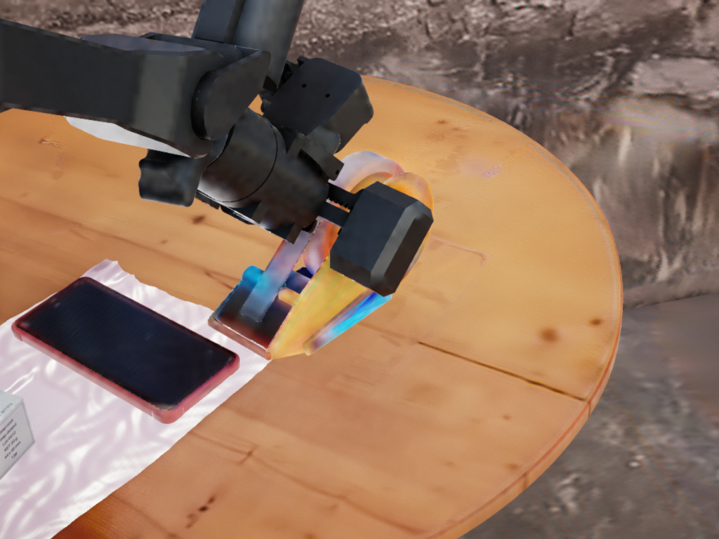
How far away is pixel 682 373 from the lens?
166.8 cm

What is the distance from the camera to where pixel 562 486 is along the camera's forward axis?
5.007ft

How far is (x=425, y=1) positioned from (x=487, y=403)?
0.742 meters

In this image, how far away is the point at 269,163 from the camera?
724mm

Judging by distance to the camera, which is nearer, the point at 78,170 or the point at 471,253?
the point at 471,253

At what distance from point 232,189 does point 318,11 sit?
0.779 metres

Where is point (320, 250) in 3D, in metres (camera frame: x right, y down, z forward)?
(-0.026, -0.013, 0.834)

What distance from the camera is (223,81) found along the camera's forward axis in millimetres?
639

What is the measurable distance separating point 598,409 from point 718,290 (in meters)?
0.311

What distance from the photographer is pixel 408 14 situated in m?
1.475

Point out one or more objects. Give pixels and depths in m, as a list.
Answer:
- red cased phone (156, 366): 0.878 m

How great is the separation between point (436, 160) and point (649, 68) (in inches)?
22.86

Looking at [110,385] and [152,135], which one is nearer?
[152,135]

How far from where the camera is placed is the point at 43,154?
1.145m

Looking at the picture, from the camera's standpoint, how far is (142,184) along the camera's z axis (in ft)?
2.277

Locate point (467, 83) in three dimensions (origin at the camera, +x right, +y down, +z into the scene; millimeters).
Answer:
(134, -232, 1535)

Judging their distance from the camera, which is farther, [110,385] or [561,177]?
[561,177]

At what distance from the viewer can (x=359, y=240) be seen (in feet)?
2.466
